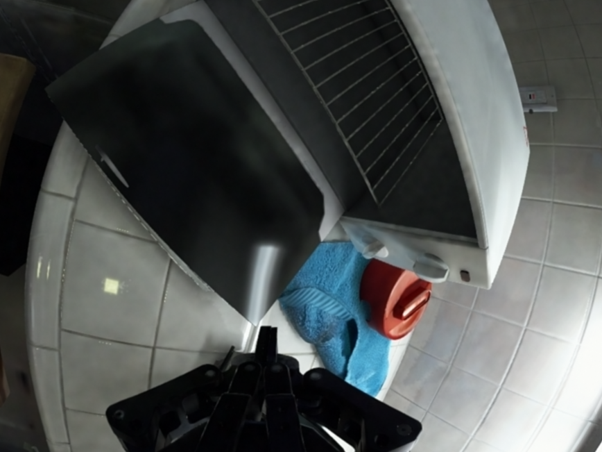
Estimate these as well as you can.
Now find how far the wire rack at column 277, row 32 is from the surface at column 492, row 337. I need it in inches. A rough figure will do. Write numbers in words.
Answer: twenty-one inches
i need the depth for the wire rack at column 277, row 32
I need it in inches. A rough figure will do. Write numbers in words.
Answer: seven inches
If you measured from the camera, would the surface at column 44, row 112 or the surface at column 492, row 337 be closer?
Answer: the surface at column 492, row 337
